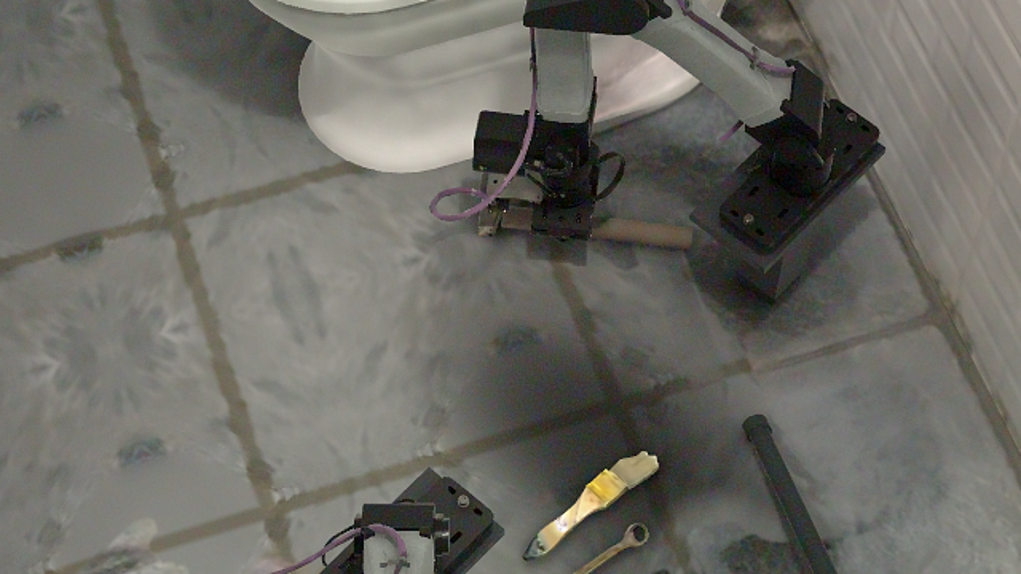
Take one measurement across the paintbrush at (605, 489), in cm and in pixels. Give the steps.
Actual span ≈ 17.7 cm
Endpoints: (525, 551), (649, 456)
Span in pixels = √((649 - 525)² + (551 - 456)²) = 156 px
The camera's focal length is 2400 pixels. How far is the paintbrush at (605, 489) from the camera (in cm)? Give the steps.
Distance from the camera = focal length · actual span / span in pixels = 2400 · 17.7 / 156 = 272.3 cm
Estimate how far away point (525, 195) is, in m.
2.677
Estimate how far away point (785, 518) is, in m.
2.618
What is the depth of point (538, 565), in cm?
258.7
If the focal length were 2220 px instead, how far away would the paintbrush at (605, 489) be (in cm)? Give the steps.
Distance from the camera = focal length · actual span / span in pixels = 2220 · 17.7 / 156 = 251.9 cm
